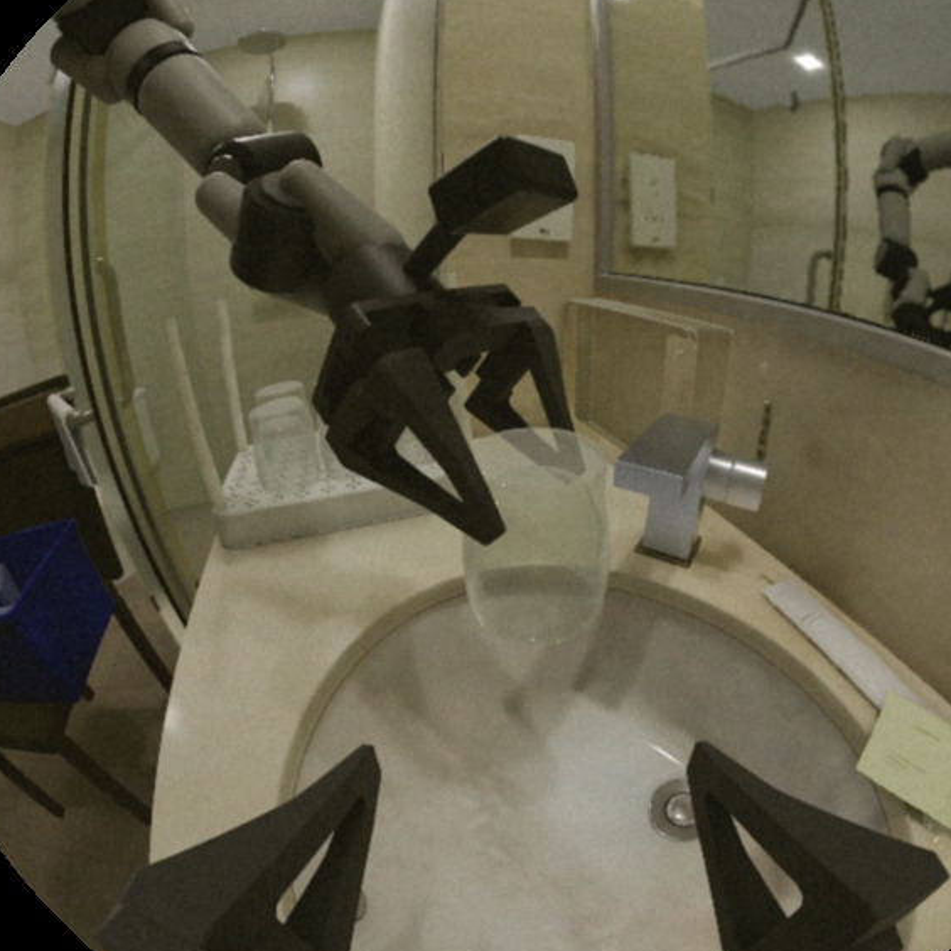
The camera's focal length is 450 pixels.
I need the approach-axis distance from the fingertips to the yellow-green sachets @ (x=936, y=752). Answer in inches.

0.9 inches

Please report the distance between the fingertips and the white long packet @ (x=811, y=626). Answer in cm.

28.7 centimetres

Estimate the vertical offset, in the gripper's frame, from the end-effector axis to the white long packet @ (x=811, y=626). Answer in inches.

down by 3.2 inches

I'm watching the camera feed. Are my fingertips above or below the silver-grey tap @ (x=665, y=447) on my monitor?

below

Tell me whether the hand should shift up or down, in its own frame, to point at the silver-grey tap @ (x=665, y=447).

up

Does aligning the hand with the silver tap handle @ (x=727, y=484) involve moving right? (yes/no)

yes

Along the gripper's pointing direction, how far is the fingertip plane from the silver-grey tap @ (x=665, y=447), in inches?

7.7 inches

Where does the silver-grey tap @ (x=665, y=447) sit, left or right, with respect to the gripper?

right

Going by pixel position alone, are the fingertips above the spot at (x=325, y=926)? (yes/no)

yes

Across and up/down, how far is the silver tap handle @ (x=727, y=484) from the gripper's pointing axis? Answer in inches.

right by 6.2 inches / up by 0.6 inches

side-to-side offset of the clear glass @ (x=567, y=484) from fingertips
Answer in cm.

right by 1.3 centimetres

